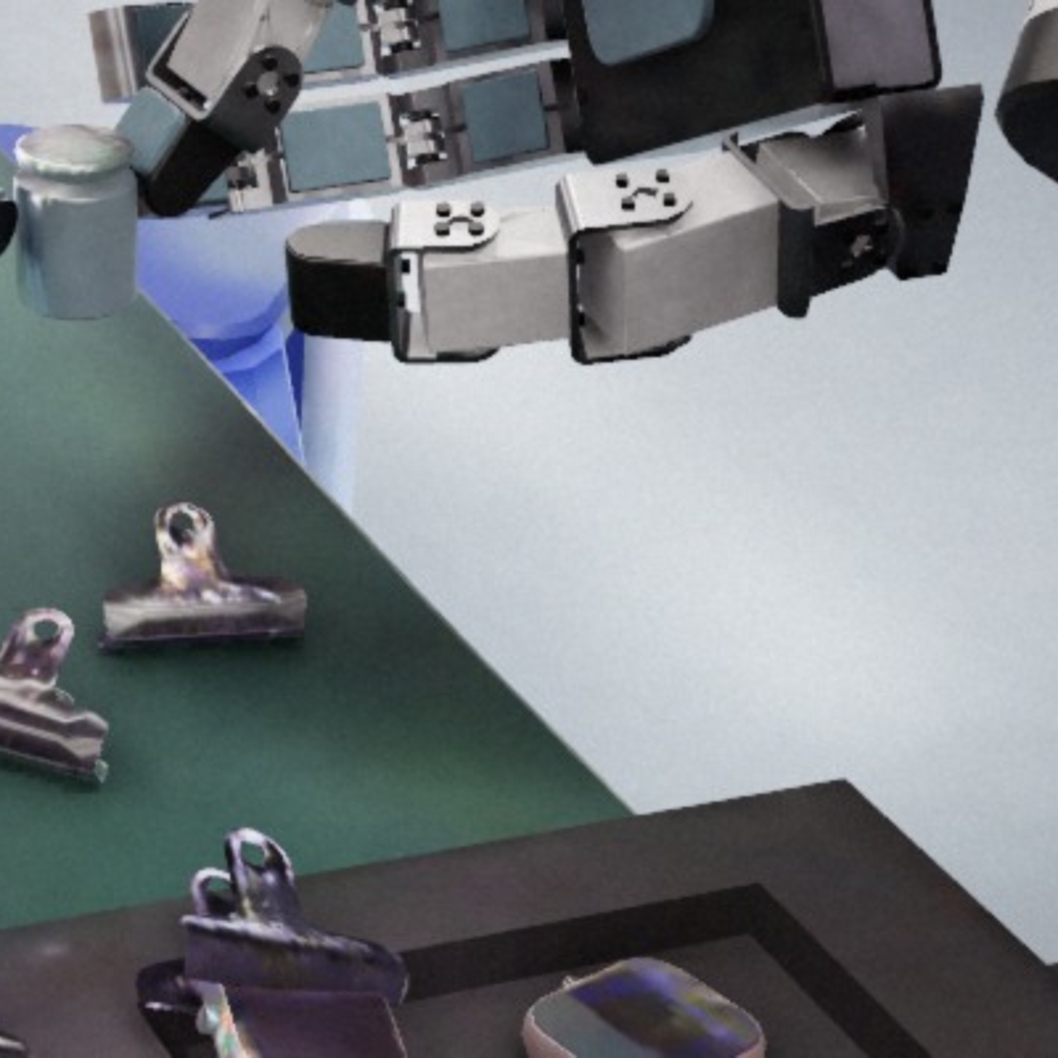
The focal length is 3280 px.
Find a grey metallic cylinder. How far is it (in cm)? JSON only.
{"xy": [72, 212], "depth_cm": 79.4}
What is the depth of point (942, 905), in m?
0.724
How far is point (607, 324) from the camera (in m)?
0.795
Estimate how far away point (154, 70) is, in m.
0.823
